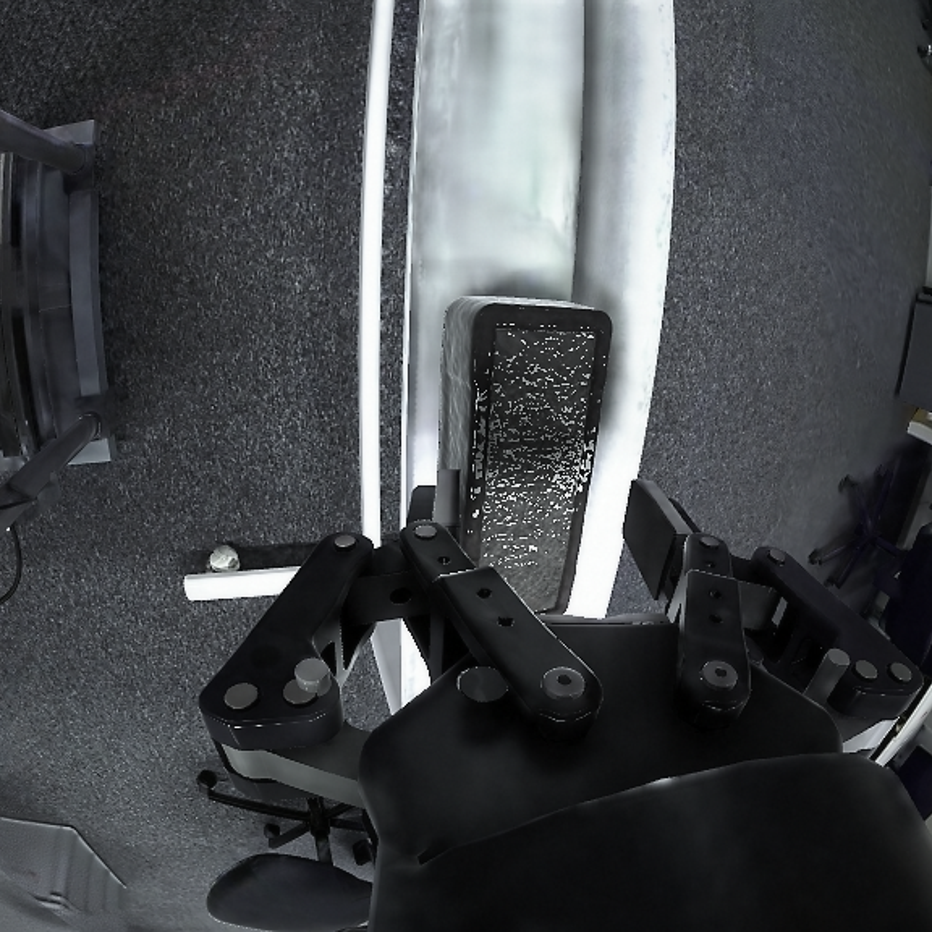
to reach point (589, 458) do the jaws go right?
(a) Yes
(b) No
(a)
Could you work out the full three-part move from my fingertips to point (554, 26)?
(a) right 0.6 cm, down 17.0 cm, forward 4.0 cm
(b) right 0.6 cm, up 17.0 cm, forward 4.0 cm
(b)
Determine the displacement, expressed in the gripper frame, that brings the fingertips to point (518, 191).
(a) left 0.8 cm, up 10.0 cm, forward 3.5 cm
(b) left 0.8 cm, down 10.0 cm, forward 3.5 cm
(a)
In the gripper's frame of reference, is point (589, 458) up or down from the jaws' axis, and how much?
up 1.0 cm
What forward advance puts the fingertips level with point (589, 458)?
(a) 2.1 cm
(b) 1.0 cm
(b)
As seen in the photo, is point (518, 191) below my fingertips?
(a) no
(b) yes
(a)
